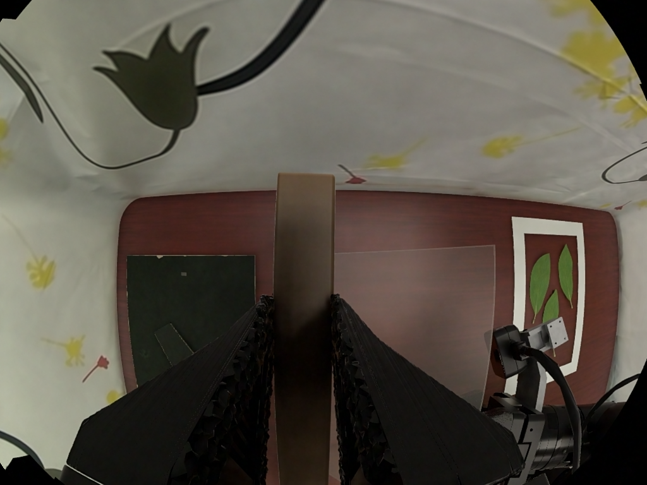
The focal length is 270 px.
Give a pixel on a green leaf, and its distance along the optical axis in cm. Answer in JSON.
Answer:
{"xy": [536, 296], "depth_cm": 32.5}

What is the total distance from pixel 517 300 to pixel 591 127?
27.0 centimetres

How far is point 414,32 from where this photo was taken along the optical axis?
10.1 cm

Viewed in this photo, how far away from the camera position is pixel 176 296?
31.7 centimetres

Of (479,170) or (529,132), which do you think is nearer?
(529,132)

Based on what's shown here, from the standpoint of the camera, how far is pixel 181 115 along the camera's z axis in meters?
0.158

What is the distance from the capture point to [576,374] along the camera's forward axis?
1.024 ft

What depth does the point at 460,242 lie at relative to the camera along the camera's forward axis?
333mm

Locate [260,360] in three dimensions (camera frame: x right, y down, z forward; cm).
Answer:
(-1.7, 3.2, 6.8)

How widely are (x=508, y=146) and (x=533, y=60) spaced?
0.117 meters

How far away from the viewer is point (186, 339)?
0.311 meters

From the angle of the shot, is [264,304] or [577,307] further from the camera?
[577,307]

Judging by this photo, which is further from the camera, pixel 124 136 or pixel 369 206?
pixel 369 206

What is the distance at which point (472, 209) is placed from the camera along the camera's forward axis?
0.338 m

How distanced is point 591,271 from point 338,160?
522mm

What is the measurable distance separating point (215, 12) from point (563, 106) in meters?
0.232

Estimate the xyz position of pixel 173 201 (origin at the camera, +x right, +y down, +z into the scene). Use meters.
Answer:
(-0.209, -0.057, 0.333)

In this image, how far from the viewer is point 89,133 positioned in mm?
150

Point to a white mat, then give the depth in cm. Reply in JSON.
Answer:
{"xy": [518, 321], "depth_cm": 32.0}
